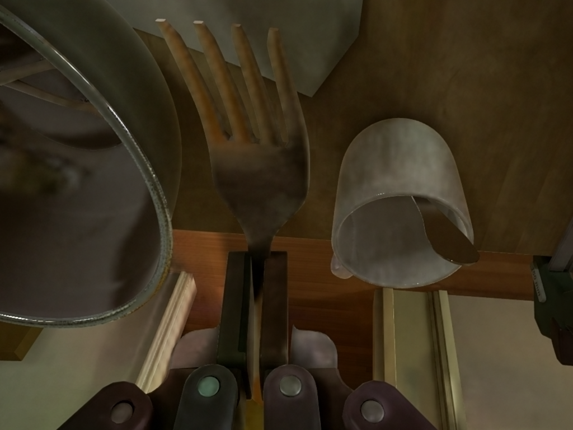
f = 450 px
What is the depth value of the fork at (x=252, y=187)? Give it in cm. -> 12.3 cm
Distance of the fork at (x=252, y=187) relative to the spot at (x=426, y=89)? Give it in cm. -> 22.8 cm
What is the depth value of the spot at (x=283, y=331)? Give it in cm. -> 11.5 cm
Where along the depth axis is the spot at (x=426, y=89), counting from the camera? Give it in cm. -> 30.9 cm
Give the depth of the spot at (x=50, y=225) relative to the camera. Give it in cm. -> 37.9 cm
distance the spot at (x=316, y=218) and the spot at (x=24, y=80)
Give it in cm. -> 25.7 cm
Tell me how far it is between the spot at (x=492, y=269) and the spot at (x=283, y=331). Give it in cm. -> 177.8 cm
